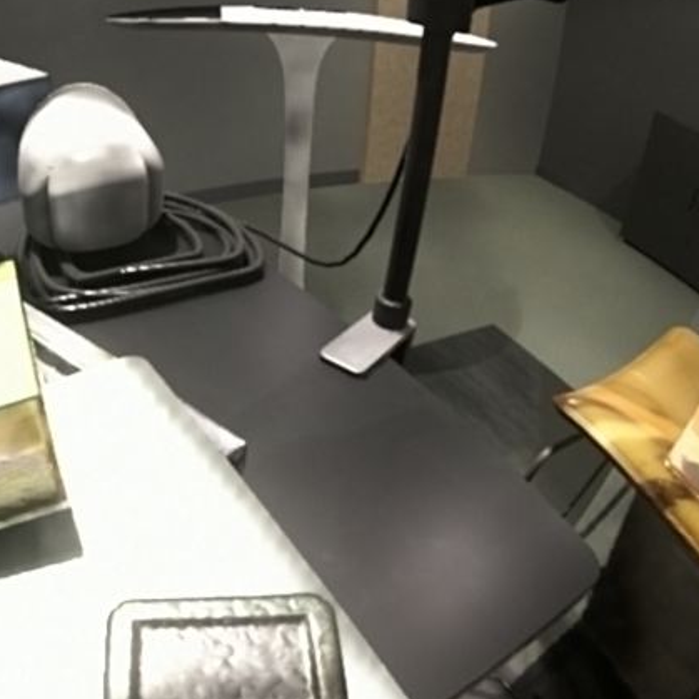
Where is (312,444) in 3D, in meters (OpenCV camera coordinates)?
(-0.018, 0.046, 0.283)

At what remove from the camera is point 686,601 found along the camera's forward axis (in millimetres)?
1035

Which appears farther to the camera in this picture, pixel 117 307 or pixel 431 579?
pixel 117 307

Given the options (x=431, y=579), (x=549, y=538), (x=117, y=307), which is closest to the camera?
(x=431, y=579)

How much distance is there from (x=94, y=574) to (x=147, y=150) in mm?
329

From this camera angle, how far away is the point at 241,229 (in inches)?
17.86

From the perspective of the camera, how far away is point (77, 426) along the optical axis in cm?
18.4

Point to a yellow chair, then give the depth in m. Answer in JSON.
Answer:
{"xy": [651, 419], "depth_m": 0.713}

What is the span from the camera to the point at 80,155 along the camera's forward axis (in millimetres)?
354

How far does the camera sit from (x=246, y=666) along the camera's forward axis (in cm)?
10.5

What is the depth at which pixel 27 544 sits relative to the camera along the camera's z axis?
14.3cm

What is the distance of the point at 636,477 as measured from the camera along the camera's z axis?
58.7 centimetres

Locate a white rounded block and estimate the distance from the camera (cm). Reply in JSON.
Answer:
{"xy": [90, 201], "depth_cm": 36.2}

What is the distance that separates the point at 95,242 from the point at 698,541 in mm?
623

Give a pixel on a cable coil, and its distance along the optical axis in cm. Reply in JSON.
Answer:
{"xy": [186, 289], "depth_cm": 37.3}

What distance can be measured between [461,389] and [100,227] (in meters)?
1.677

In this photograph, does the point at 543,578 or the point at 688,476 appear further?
the point at 688,476

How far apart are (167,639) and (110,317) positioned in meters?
0.279

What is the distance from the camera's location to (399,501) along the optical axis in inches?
10.38

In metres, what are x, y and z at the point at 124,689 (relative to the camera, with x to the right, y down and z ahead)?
(-0.041, 0.064, 0.093)
